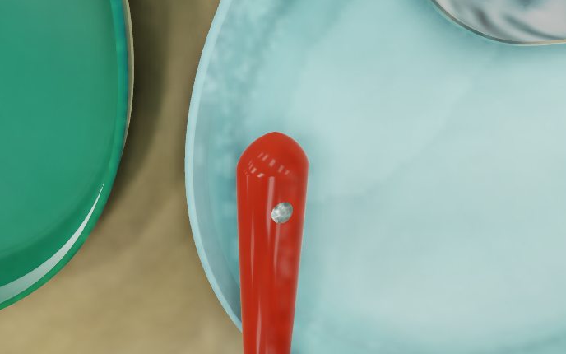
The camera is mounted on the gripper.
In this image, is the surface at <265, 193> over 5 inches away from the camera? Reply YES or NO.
NO.

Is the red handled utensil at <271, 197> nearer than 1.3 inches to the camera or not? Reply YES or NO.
NO.

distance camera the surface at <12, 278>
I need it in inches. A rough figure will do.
4 inches.

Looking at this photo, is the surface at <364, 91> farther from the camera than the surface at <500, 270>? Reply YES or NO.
NO.

